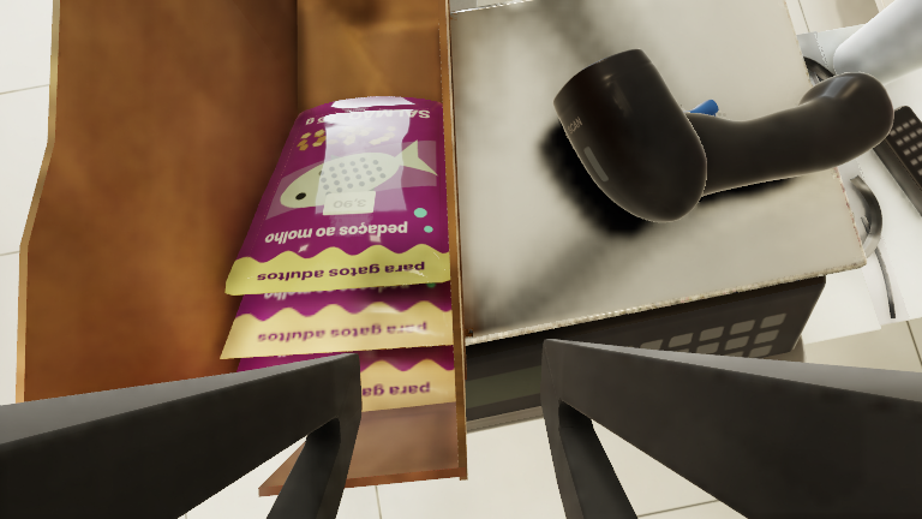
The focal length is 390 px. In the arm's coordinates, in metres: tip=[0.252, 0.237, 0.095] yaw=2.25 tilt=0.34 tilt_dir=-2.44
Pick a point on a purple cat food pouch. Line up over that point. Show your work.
Purple cat food pouch: pixel (313, 231)
Where the gripper would land: (457, 342)
Offset right in the image ≈ -0.064 m
Offset up in the image ≈ 0.049 m
Image right, in the arm's axes = (cos(yaw), sin(yaw)) = (cos(2.25), sin(2.25)) = (-0.628, 0.778)
Image up, in the arm's axes = (-sin(yaw), cos(yaw)) = (-0.778, -0.628)
Move = offset right × image right + offset up × image up = -0.064 × (-0.628, 0.778) + 0.049 × (-0.778, -0.628) = (0.002, -0.081) m
Target = tip + move = (0.252, 0.237) + (0.002, -0.081) = (0.254, 0.156) m
Length of the move = √(0.002² + (-0.081)²) = 0.081 m
Lined up before the move (within 0.02 m)? 0.081 ≥ 0.02, so no
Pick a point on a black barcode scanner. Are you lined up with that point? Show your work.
Black barcode scanner: pixel (650, 141)
Where the gripper would land: (457, 342)
Offset right in the image ≈ 0.094 m
Offset up in the image ≈ 0.095 m
Image right, in the arm's axes = (cos(yaw), sin(yaw)) = (cos(2.25), sin(2.25)) = (-0.628, 0.778)
Image up, in the arm's axes = (-sin(yaw), cos(yaw)) = (-0.778, -0.628)
Move = offset right × image right + offset up × image up = 0.094 × (-0.628, 0.778) + 0.095 × (-0.778, -0.628) = (-0.133, 0.013) m
Target = tip + move = (0.252, 0.237) + (-0.133, 0.013) = (0.119, 0.250) m
Length of the move = √((-0.133)² + 0.013²) = 0.134 m
Lined up (within 0.02 m)? 0.134 ≥ 0.02, so no
